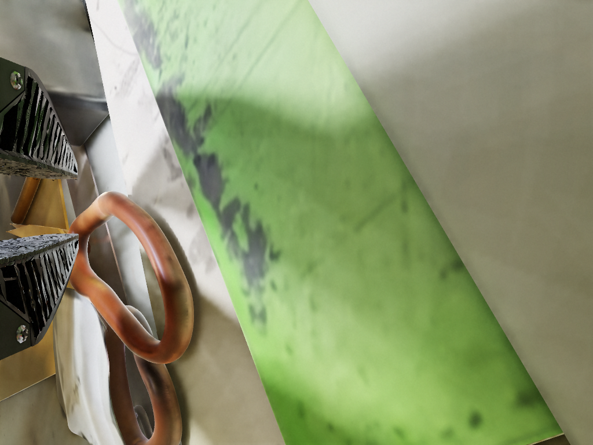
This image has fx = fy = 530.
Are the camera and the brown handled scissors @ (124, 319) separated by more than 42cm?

No

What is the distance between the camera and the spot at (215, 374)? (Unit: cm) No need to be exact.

Close to 17cm.

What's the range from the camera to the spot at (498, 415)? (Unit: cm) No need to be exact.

It's 8cm away.

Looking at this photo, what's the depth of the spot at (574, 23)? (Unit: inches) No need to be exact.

The spot at (574, 23) sits about 3in away.

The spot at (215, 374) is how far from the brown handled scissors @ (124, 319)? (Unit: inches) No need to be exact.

The distance is about 2in.

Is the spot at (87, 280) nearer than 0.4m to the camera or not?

Yes

